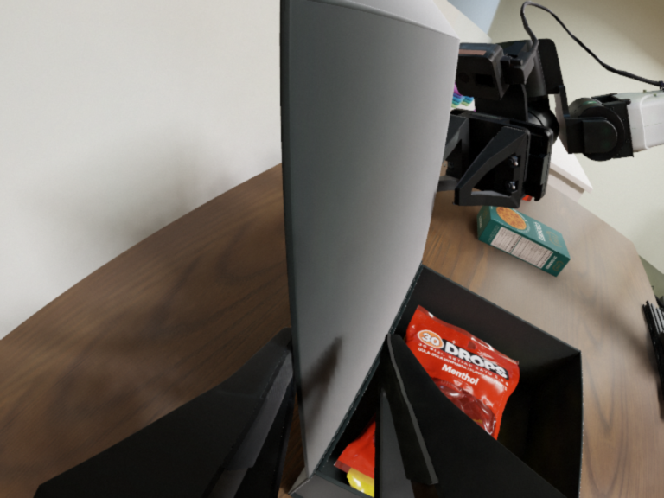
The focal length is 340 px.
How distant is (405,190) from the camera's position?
0.14 meters

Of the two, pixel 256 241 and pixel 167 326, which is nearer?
pixel 167 326

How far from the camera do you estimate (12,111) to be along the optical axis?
0.18 metres

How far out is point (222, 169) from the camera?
50.5cm

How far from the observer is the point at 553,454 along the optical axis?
20.1cm

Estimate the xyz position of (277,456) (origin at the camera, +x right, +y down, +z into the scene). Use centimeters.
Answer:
(-1.4, 5.2, 7.5)

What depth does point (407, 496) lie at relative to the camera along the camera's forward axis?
67 mm

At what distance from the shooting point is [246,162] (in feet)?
1.81

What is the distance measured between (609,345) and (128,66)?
718mm

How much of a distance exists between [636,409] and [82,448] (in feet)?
2.04

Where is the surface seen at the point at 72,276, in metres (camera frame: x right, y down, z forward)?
(-0.314, 0.033, 0.330)

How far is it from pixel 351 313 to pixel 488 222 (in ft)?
1.41

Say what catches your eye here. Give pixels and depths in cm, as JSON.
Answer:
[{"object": "teal cookie box", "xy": [513, 232], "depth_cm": 46.5}]

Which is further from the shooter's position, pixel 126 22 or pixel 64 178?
pixel 64 178

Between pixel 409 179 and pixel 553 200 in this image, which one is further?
pixel 553 200

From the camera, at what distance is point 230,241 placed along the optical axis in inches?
14.50

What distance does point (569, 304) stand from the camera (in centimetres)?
43.3

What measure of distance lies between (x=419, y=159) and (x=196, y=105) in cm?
34.7
